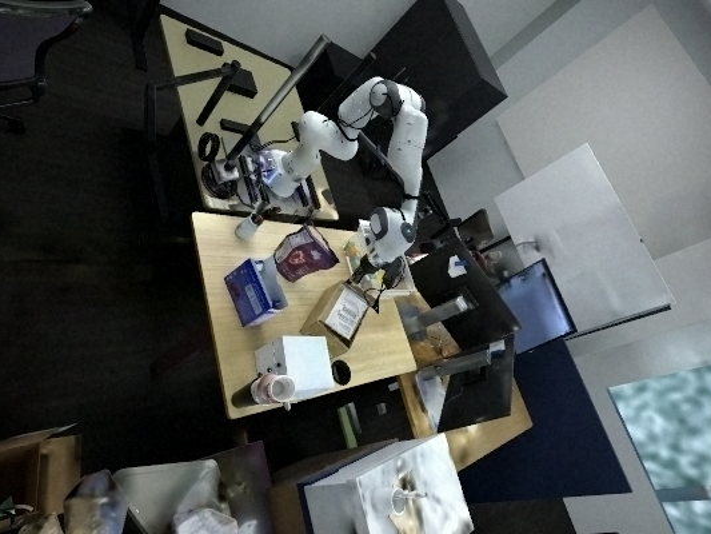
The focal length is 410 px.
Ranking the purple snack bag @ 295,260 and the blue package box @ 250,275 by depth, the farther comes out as the purple snack bag.
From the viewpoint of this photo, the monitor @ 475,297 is 6ft away.
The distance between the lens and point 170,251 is 7ft.
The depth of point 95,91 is 8ft.
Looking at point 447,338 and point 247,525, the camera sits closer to point 247,525.
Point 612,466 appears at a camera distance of 7ft.
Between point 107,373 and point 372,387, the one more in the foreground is point 107,373.
